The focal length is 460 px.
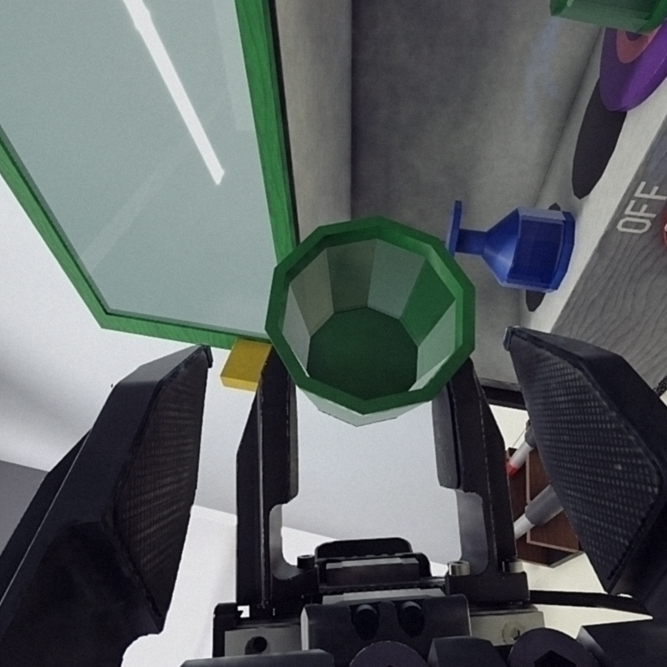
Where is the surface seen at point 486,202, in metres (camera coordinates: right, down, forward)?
(0.118, -0.100, 0.356)

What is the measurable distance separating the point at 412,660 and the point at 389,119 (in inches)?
13.57

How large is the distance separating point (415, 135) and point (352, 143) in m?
0.046

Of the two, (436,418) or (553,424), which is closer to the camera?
(553,424)

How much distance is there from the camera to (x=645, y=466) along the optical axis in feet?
0.196

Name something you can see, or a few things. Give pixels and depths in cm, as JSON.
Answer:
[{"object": "blue goblet", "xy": [522, 245], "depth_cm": 24.6}, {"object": "beaker", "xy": [357, 339], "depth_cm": 14.7}, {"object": "roundel", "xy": [626, 71], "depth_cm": 19.7}]

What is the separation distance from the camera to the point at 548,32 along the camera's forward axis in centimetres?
26.7

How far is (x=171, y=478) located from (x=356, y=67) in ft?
1.000

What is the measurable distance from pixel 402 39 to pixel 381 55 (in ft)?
0.051

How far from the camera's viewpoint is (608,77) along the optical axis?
0.716ft

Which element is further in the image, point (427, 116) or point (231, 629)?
point (427, 116)

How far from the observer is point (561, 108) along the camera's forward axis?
0.295m

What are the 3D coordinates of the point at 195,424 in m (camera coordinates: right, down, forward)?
(-0.027, 0.018, 0.092)

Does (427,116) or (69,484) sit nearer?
(69,484)

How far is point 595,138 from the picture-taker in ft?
0.774

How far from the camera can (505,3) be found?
10.32 inches

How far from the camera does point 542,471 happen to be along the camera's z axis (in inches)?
14.75

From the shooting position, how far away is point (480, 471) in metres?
0.120
